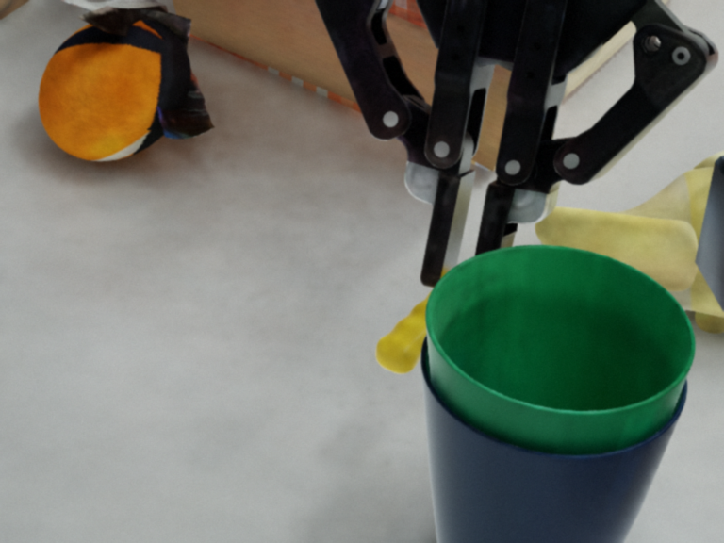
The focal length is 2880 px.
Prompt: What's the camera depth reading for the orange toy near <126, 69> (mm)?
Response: That's 1016 millimeters.

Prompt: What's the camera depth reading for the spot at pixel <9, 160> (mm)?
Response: That's 1046 millimeters.

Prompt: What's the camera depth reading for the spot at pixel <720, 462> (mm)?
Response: That's 950 millimeters.

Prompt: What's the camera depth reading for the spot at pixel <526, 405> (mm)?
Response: That's 812 millimeters.

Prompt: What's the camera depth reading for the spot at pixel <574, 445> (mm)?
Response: That's 821 millimeters.

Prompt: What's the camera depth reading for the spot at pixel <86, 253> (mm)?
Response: That's 1007 millimeters.

